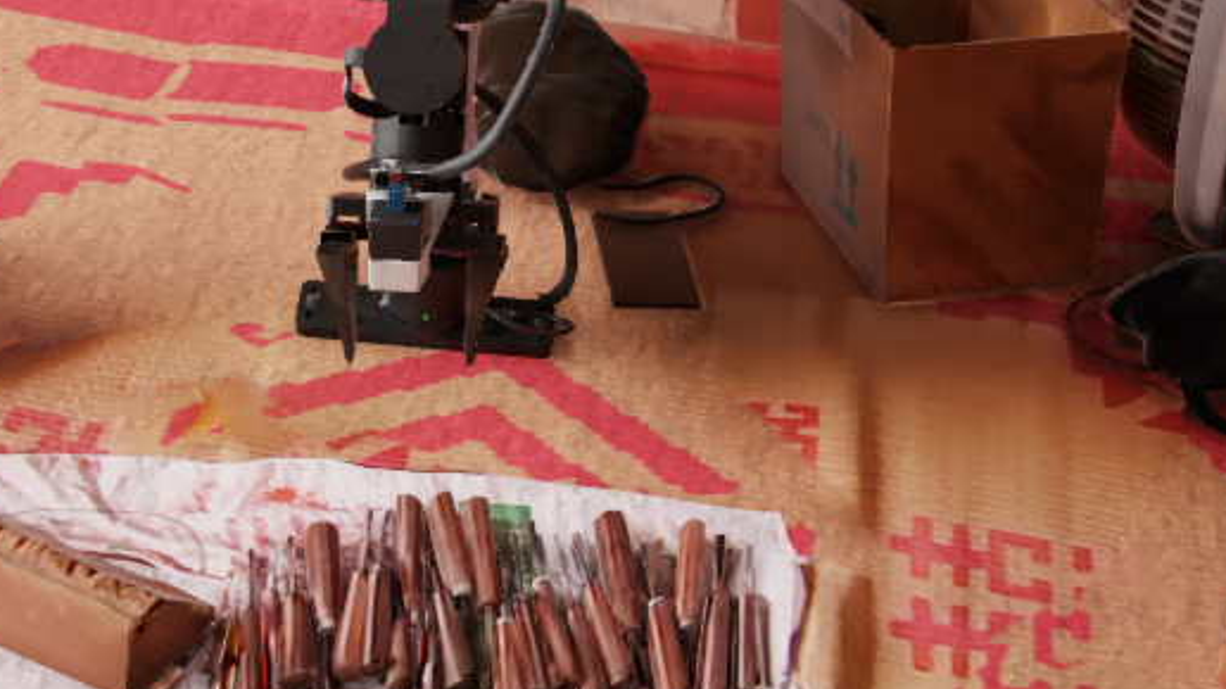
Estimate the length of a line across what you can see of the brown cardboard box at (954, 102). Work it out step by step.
True size ≈ 29.4 cm
Opposite edges: (781, 107), (1119, 98)
Apparent size = √((1119 − 781)² + (107 − 98)²) = 338 px
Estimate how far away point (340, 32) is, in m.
2.519
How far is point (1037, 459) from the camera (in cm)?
197.6
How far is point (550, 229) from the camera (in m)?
2.227
